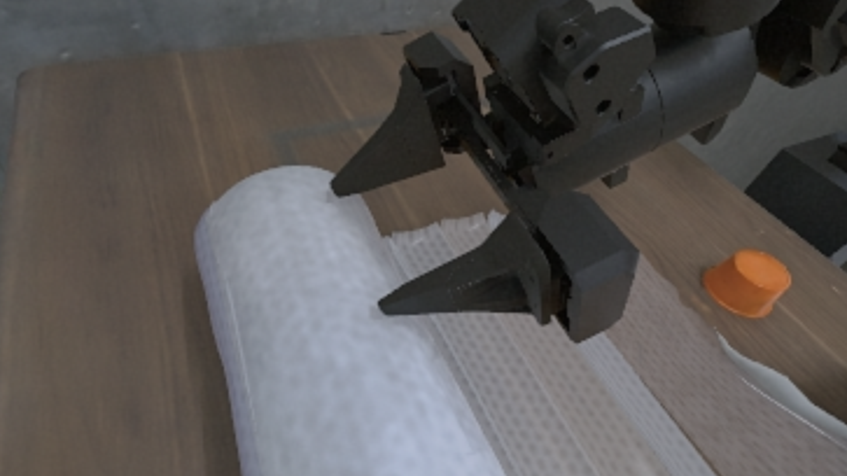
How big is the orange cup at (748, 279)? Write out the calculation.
Physical size ≈ 6.2 cm
Edge pixels: (723, 305), (772, 256)
Size in pixels = sqrt((772 - 723)^2 + (305 - 256)^2) = 69 px
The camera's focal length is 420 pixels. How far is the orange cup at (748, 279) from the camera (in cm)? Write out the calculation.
Depth = focal length * physical size / size in pixels = 420 * 6.2 / 69 = 37.7 cm
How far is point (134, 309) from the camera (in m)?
0.331
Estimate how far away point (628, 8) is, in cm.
82.5
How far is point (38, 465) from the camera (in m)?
0.260
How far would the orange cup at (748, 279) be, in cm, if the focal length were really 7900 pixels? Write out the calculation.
Depth = focal length * physical size / size in pixels = 7900 * 6.2 / 69 = 709.9 cm
